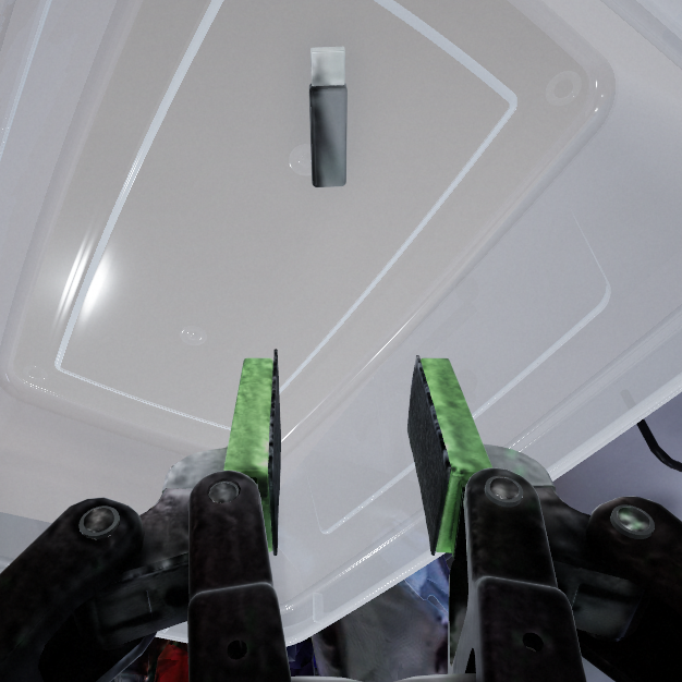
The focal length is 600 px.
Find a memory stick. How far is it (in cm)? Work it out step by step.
Position in the image: (332, 141)
Edge pixels: (327, 46), (327, 187)
Span in pixels = 187 - 46 = 141 px
Real span ≈ 5.2 cm
Depth = focal length · real span / span in pixels = 600 · 5.2 / 141 = 22.1 cm
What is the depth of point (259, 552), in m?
0.089
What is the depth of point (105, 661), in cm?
9.8
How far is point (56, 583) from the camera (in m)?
0.084
